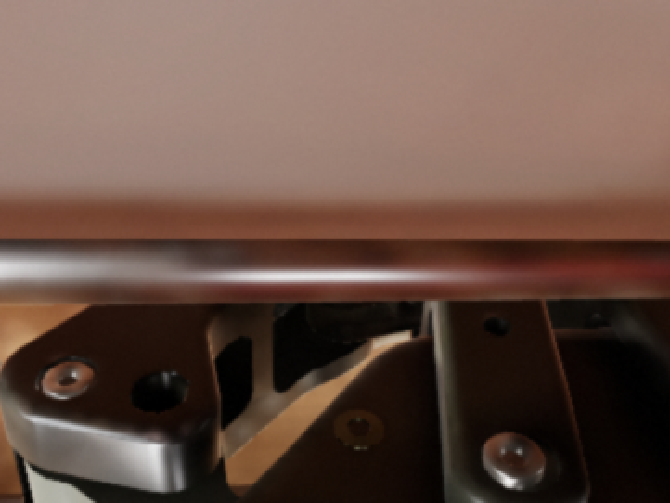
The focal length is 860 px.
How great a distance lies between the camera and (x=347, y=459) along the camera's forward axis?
84 millimetres

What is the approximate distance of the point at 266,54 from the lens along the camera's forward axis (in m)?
0.023

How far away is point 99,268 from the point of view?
0.068ft

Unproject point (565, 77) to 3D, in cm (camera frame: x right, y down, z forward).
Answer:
(0.7, -0.5, 2.5)

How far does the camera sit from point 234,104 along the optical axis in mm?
22

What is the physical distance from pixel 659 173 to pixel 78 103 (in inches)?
0.62

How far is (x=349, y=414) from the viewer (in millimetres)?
88

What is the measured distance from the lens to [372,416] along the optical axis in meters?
0.088

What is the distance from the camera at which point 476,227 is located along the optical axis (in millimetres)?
23

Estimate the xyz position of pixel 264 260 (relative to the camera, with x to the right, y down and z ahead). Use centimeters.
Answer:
(-0.2, 0.0, 2.2)

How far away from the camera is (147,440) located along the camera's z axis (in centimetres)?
8.1

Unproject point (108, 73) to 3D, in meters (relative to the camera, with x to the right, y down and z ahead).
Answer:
(-0.006, -0.005, 0.022)

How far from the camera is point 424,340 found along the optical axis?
0.326 feet
